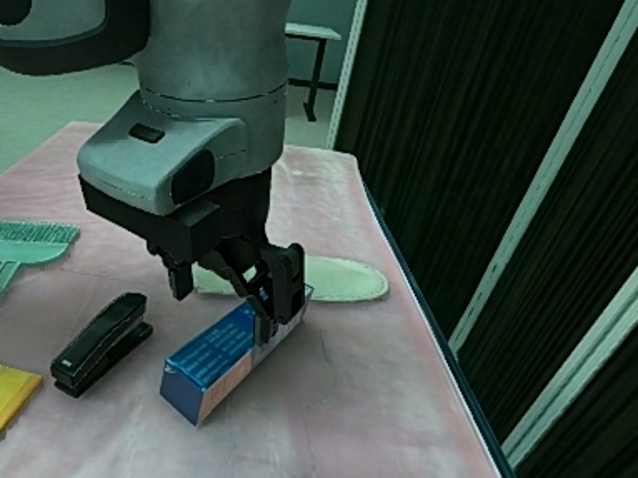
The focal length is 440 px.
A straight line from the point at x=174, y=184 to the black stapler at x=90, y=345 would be 0.254 metres long.
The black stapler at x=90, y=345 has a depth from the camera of 0.382 metres.
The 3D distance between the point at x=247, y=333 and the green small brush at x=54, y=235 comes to 0.362 metres.
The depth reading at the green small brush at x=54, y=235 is 0.590 metres.
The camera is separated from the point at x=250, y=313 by 0.468 metres.
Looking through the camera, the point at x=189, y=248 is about 0.230 metres away.
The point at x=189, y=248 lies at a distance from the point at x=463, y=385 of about 0.405 metres.
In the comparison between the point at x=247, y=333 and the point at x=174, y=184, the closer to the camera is the point at x=174, y=184.
